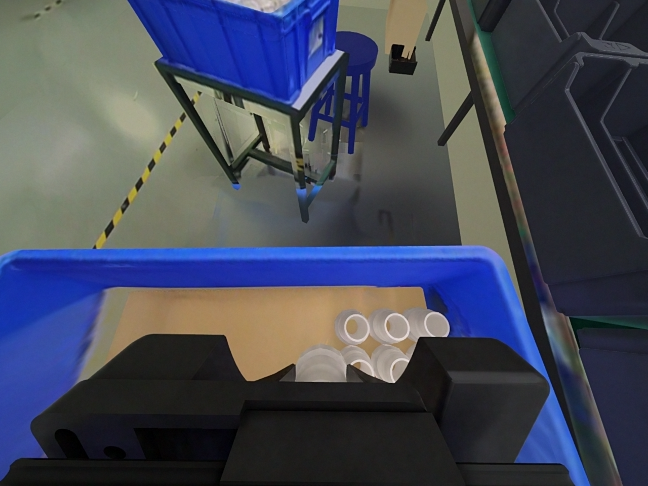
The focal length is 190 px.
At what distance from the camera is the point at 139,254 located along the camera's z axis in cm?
17.8

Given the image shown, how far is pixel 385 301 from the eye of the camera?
283 mm

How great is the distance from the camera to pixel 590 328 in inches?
6.53

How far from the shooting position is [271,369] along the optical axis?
0.249m

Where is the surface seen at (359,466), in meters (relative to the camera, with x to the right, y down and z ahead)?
(0.004, 0.028, 0.024)

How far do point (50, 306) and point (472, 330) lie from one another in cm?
44.4

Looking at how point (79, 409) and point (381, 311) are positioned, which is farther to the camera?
point (381, 311)

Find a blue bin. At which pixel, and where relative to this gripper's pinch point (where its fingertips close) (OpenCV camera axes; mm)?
[204,40], offset (-293, -592, 339)

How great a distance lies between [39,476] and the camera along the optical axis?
0.027m

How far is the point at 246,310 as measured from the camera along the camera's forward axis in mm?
275

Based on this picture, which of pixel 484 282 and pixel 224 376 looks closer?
pixel 224 376

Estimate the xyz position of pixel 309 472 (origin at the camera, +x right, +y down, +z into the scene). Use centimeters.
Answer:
(-0.2, 2.8, 2.3)

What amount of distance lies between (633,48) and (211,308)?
572 mm

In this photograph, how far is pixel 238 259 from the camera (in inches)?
7.03

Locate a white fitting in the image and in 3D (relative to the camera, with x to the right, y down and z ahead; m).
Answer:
(395,319), at (0.091, 0.098, 0.245)

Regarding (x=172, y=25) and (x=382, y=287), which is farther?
(x=172, y=25)

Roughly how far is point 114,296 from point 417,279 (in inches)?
16.16

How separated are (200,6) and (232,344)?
2.219ft

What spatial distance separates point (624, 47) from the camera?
0.656 feet
